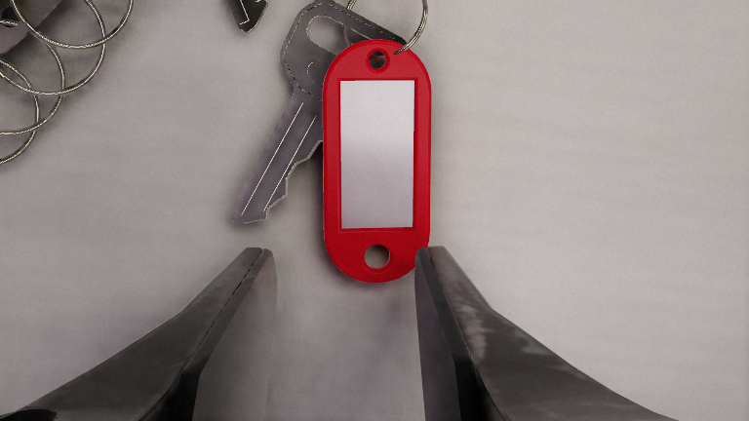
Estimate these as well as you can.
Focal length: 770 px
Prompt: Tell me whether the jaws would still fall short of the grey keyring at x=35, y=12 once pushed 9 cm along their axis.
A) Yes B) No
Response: B

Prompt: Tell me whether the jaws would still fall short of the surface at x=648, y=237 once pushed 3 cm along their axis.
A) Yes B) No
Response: B

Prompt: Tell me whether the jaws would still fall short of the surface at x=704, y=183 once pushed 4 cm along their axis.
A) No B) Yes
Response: A

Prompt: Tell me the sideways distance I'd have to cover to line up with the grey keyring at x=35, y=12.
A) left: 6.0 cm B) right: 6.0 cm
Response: A

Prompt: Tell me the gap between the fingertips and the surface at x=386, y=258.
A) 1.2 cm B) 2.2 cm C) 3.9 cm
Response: B

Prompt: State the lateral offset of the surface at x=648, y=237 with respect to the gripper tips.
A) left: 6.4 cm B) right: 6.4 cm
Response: B

